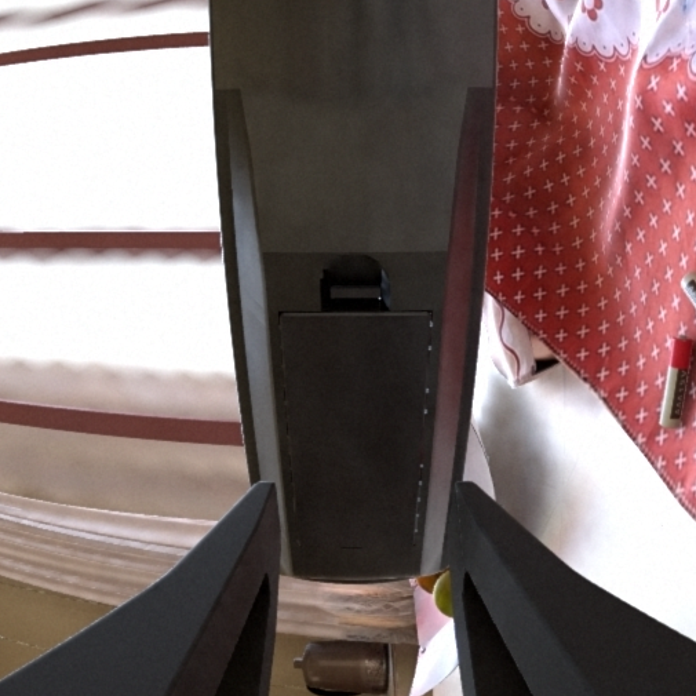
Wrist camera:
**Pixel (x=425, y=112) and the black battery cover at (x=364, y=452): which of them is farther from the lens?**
the black battery cover at (x=364, y=452)

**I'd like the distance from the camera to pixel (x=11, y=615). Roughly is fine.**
about 1.40 meters

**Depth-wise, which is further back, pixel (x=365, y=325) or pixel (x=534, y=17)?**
pixel (x=534, y=17)

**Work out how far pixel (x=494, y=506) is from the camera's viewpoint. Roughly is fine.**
about 0.08 meters

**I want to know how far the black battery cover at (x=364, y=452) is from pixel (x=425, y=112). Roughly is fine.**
about 0.06 meters

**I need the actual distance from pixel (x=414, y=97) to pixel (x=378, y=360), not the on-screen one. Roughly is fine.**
about 0.04 meters

